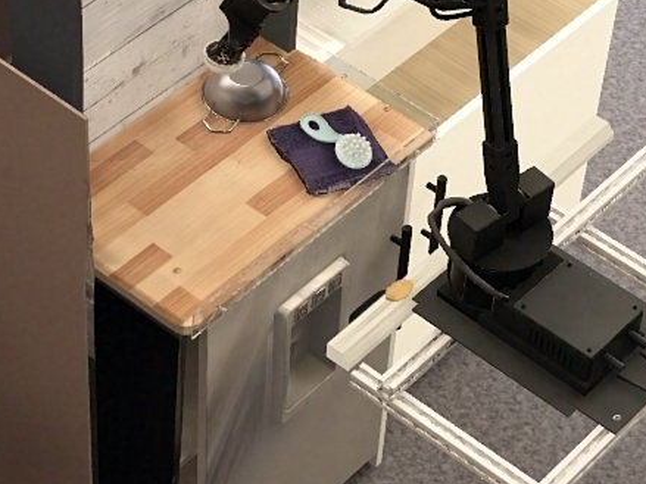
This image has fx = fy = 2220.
- Which of the two, the light blue brush seen at (350,153) or the spot at pixel (453,387), is further from the camera?
= spot at pixel (453,387)
- Which one is farther, camera-wise: the silver metal wok seen at (227,97) or the spot at pixel (634,133)?
= spot at pixel (634,133)
- I'd like the distance from the camera to the spot at pixel (321,470). Report lengths in metres. Digits only.
= 2.73
- Estimate how far the light blue brush seen at (350,153) lies from the silver metal wok seen at (227,97) in the physical scene. Report lengths in metres. Digits only.
= 0.16
- camera to the spot at pixel (253,9) distance pls
Report lengths in metres. Digits only.
= 2.31
- Depth estimate for the spot at pixel (489,314), please. Report lengths in metres. Digits only.
= 2.22
- distance from camera to the spot at pixel (620,344), in metres? Digits only.
= 2.18
